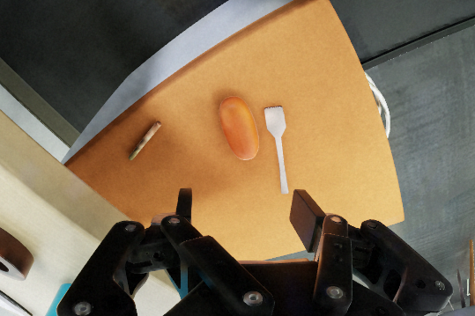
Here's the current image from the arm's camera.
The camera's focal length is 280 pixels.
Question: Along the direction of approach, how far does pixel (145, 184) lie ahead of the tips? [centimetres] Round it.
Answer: 26

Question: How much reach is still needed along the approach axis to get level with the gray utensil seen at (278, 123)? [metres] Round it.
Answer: 0.17

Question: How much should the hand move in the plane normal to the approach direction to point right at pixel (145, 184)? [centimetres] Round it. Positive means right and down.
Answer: -11, 10

